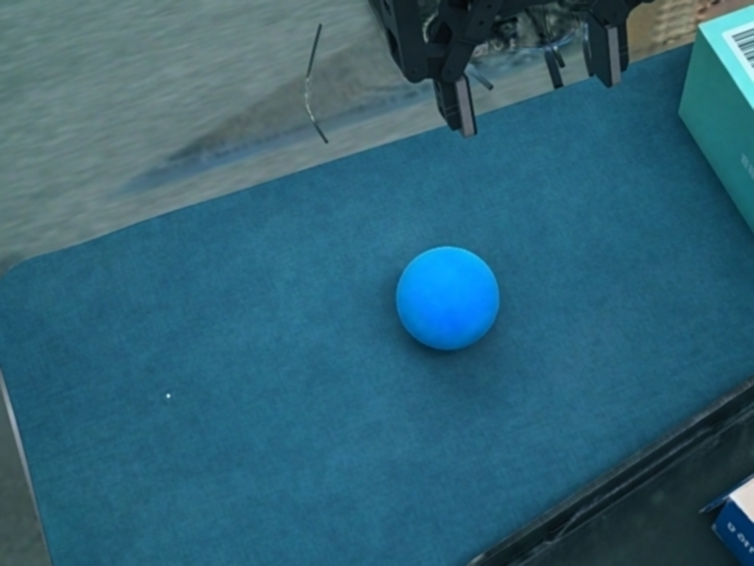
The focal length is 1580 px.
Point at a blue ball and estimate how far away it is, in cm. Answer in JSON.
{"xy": [461, 304], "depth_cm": 94.9}
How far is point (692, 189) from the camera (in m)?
1.055
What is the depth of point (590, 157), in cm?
107.1
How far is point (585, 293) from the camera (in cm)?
101.5
